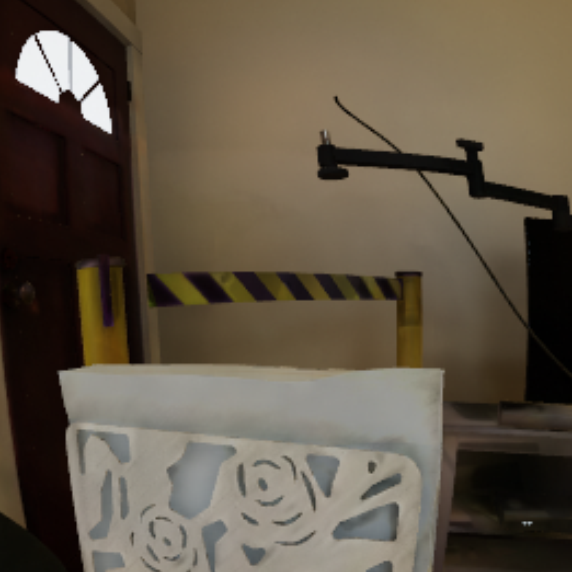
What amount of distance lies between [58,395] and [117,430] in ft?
3.909

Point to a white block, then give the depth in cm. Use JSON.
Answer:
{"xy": [193, 502], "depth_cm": 17.7}

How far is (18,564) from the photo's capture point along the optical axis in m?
0.277

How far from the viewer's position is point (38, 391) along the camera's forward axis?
1.140m

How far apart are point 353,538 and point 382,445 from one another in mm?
32

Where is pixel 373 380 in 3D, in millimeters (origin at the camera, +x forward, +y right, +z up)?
(153, 27, -28)

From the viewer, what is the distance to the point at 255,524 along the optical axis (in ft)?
0.534

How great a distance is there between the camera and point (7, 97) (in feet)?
3.613

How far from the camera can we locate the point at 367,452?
0.148 m

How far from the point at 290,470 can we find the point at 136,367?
91 mm

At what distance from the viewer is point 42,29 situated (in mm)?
1292

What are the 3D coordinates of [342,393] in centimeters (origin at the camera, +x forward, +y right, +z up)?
(15.5, 1.8, -3.3)

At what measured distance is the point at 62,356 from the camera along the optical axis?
4.186 ft

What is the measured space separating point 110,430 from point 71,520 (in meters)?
1.276

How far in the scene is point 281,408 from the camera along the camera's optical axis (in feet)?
0.534
